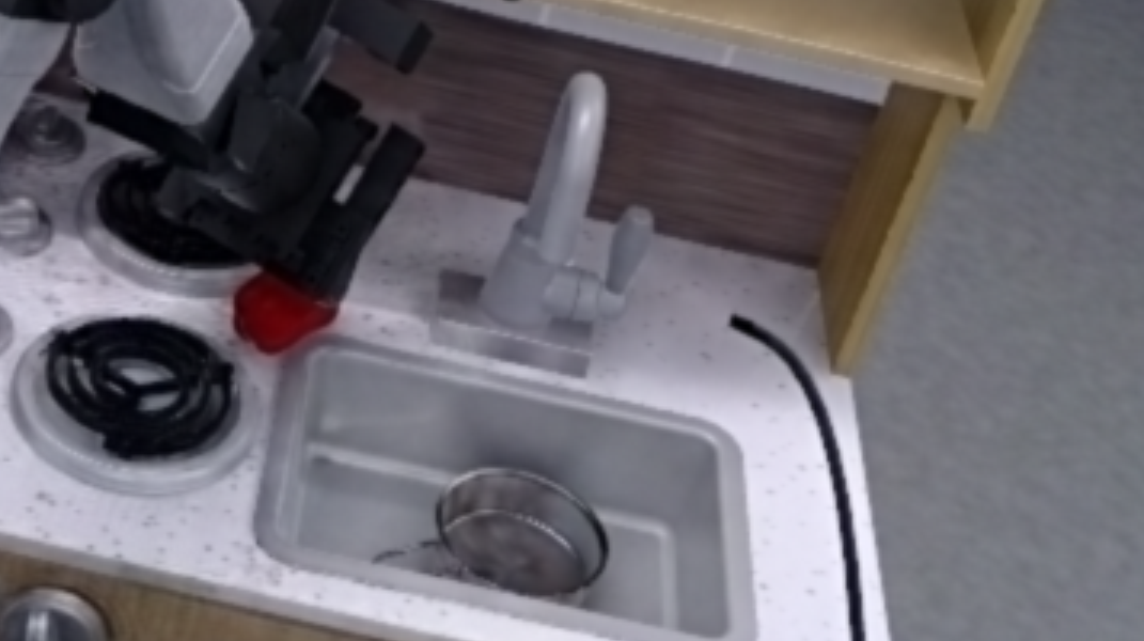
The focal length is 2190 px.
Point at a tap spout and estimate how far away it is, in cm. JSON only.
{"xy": [559, 209], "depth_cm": 113.6}
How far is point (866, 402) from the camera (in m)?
2.30
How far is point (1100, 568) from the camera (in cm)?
214.4
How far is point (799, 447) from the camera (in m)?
1.24
